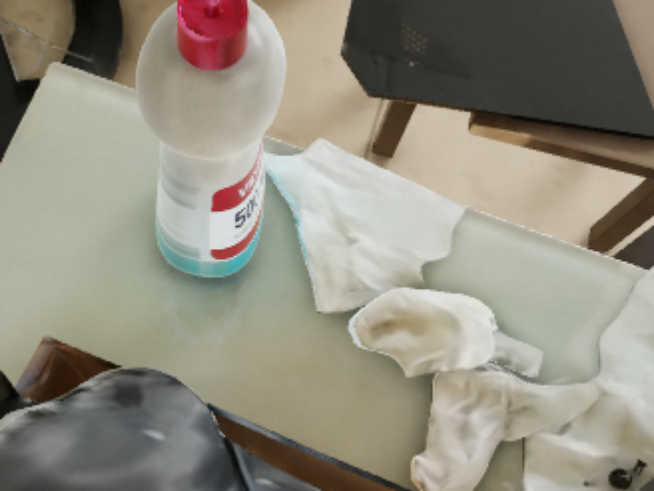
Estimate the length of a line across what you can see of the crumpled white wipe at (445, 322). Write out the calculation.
Actual size ~ 4.4 cm
Endpoints: (445, 293), (445, 372)
Size in pixels = 372 - 293 = 79 px
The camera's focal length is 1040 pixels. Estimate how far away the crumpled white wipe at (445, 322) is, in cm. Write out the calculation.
Depth = focal length * actual size / size in pixels = 1040 * 4.4 / 79 = 57.9 cm
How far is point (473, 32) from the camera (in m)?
1.064
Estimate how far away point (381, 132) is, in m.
1.433
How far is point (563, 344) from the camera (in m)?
0.588
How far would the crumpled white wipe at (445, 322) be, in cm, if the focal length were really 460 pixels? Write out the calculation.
Depth = focal length * actual size / size in pixels = 460 * 4.4 / 79 = 25.6 cm
